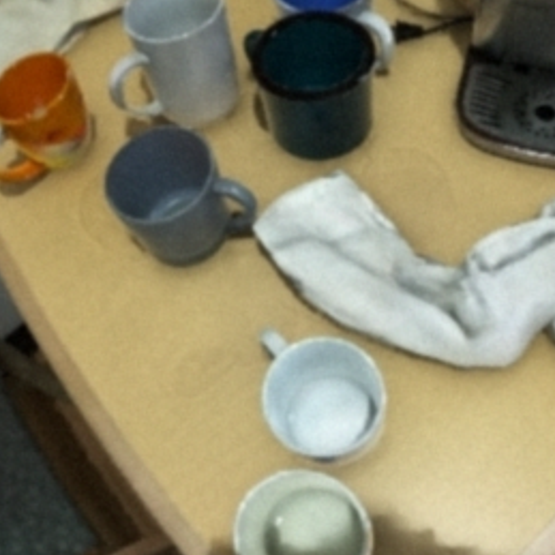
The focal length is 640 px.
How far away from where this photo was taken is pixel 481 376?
1.516 feet

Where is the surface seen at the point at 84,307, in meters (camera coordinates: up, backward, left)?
(-0.028, -0.538, 0.166)

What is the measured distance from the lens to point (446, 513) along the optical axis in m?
0.425

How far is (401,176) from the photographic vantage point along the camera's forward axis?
54.5cm

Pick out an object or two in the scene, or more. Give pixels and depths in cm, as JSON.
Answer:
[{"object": "orange mug", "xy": [22, 112], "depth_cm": 59.0}]

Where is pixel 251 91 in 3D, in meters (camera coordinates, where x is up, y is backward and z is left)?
(0.181, -0.612, 0.028)

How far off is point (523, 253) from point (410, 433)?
15.5cm

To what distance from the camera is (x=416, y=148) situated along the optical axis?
1.821ft

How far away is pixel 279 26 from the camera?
1.695ft

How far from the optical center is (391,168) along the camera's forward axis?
0.550m

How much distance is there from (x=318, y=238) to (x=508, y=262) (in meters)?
0.149

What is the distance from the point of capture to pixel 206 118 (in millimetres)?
582

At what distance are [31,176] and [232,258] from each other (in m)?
0.219

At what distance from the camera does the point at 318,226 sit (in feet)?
1.669
